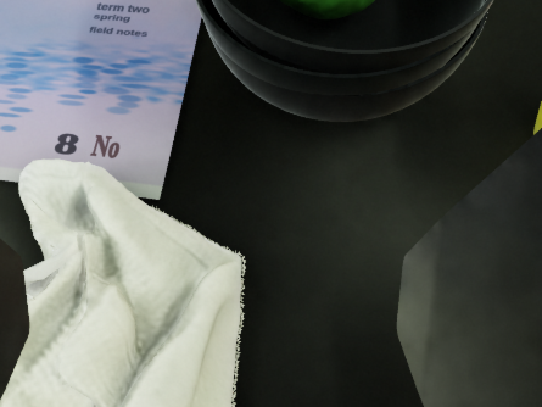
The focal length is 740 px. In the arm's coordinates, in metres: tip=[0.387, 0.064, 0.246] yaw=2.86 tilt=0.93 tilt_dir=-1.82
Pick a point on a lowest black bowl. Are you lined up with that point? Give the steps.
Lowest black bowl: pixel (385, 101)
Spot straight below the gripper: below the image
Gap right in the image ≈ 0.075 m
Gap up in the image ≈ 0.195 m
Image right, in the arm's axes = (cos(yaw), sin(yaw)) = (cos(2.86), sin(2.86)) = (-0.961, 0.278)
Image up, in the arm's axes = (-sin(yaw), cos(yaw)) = (-0.278, -0.961)
Move = gap right * image right + gap up * image up = 0.075 * (-0.961, 0.278) + 0.195 * (-0.278, -0.961) = (-0.126, -0.167) m
Goal = tip + move = (0.387, 0.064) + (-0.126, -0.167) = (0.261, -0.103) m
Length of the move = sqrt((-0.126)^2 + (-0.167)^2) = 0.209 m
Lined up (within 0.02 m)? 0.209 >= 0.02, so no
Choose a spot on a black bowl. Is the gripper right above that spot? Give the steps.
Black bowl: pixel (256, 68)
Spot straight below the gripper: below the image
Gap right in the image ≈ 0.007 m
Gap up in the image ≈ 0.206 m
Image right, in the arm's axes = (cos(yaw), sin(yaw)) = (cos(2.86), sin(2.86)) = (-0.961, 0.278)
Image up, in the arm's axes = (-sin(yaw), cos(yaw)) = (-0.278, -0.961)
Move = gap right * image right + gap up * image up = 0.007 * (-0.961, 0.278) + 0.206 * (-0.278, -0.961) = (-0.064, -0.196) m
Goal = tip + move = (0.387, 0.064) + (-0.064, -0.196) = (0.323, -0.132) m
Length of the move = sqrt((-0.064)^2 + (-0.196)^2) = 0.206 m
Lined up (within 0.02 m)? 0.206 >= 0.02, so no
